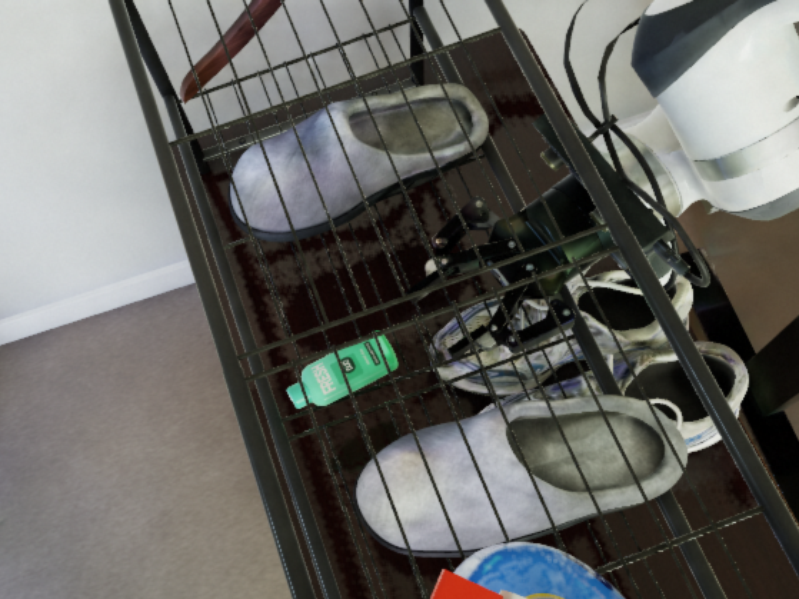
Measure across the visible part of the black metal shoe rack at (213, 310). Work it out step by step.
True span ≈ 29.6 cm
Opposite edges: (234, 410), (658, 279)
Apparent span = sqrt((658 - 234)^2 + (410 - 279)^2) = 444 px
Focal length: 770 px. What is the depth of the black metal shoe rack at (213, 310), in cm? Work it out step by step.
Depth = focal length * true span / apparent span = 770 * 29.6 / 444 = 51.3 cm
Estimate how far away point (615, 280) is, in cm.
78.7
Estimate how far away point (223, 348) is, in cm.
52.7
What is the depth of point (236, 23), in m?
0.73
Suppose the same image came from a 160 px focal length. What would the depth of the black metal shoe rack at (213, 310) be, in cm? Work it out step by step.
Depth = focal length * true span / apparent span = 160 * 29.6 / 444 = 10.7 cm
